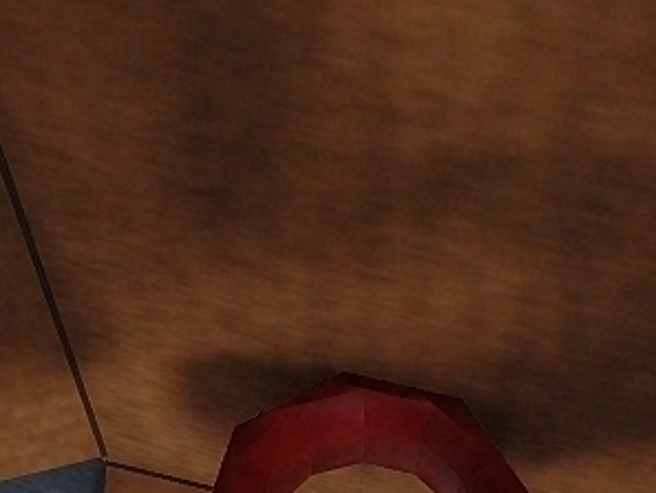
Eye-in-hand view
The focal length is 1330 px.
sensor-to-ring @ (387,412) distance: 14.2cm
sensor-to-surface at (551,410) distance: 13.9cm
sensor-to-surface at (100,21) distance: 10.7cm
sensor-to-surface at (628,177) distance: 10.5cm
